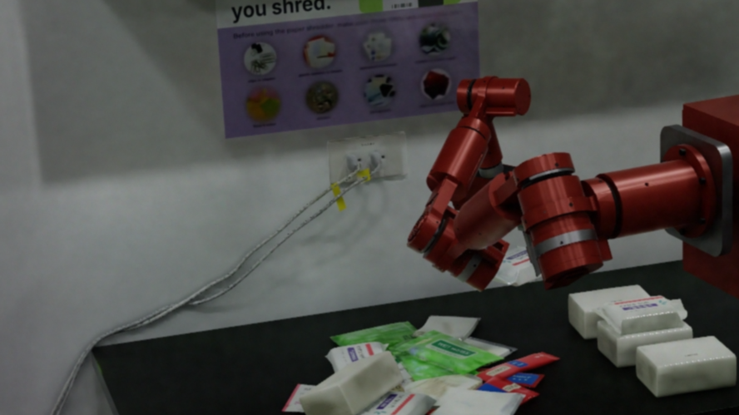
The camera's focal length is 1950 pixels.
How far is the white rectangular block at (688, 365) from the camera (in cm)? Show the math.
Real size ~ 14.7 cm
Endpoints: (636, 373), (736, 358)
Apparent size = sqrt((736 - 636)**2 + (373 - 358)**2) = 101 px
Distance = focal length * real size / apparent size = 1950 * 14.7 / 101 = 283.8 cm
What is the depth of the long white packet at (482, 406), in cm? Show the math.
Real size ~ 10.7 cm
Endpoints: (442, 404), (517, 409)
Apparent size = sqrt((517 - 442)**2 + (409 - 404)**2) = 75 px
Distance = focal length * real size / apparent size = 1950 * 10.7 / 75 = 278.2 cm
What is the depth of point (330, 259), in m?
3.130
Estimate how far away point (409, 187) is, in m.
3.139
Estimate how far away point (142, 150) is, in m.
2.987
